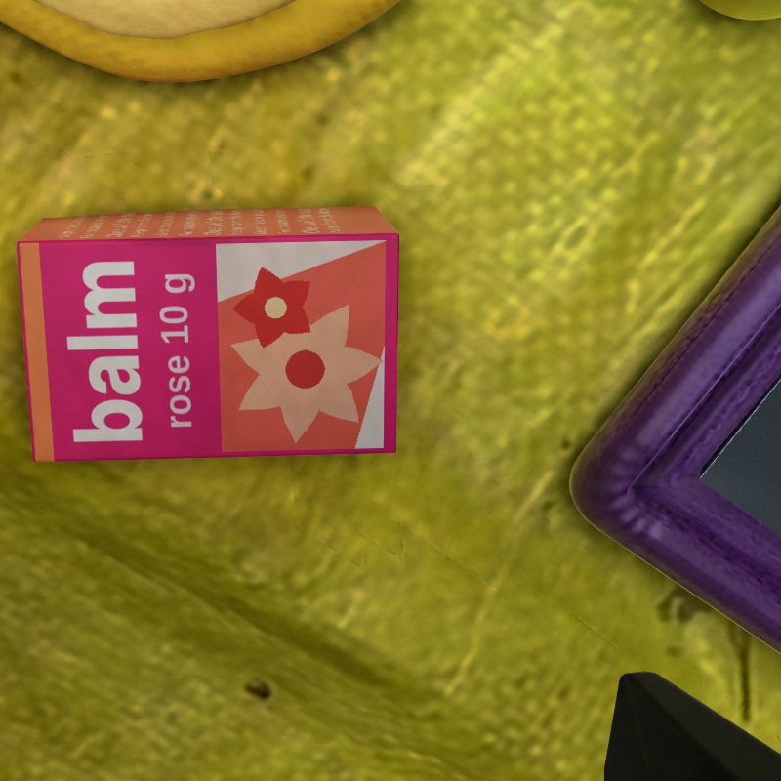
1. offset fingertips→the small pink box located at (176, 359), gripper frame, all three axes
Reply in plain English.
0.5 cm left, 0.3 cm up and 7.2 cm forward from the fingertips.
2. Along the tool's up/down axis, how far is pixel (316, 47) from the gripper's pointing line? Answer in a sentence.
Jog 4.1 cm up.
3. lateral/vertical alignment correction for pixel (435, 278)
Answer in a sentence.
You'd go 3.8 cm right and 0.1 cm up.
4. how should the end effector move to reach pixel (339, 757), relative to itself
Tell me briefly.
Looks like 2.3 cm right, 8.9 cm down and 8.4 cm forward.
